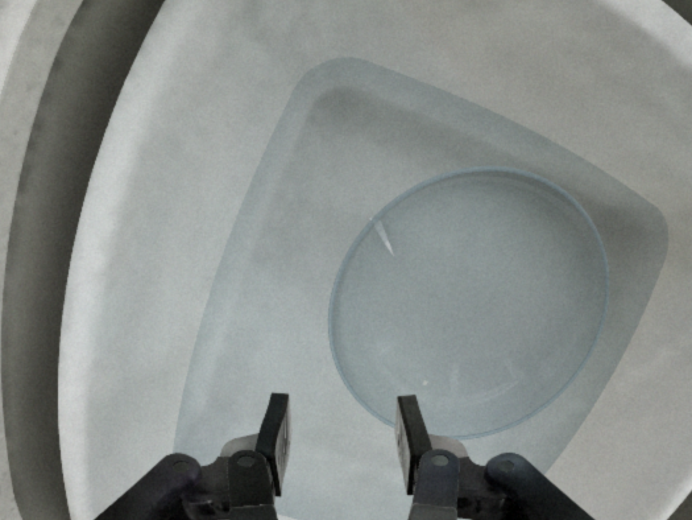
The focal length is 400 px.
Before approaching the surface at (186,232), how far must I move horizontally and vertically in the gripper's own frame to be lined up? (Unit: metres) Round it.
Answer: 0.06 left / 0.07 up
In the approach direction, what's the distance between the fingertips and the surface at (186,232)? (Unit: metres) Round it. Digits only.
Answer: 0.02
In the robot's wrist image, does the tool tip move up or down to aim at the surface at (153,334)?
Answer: up
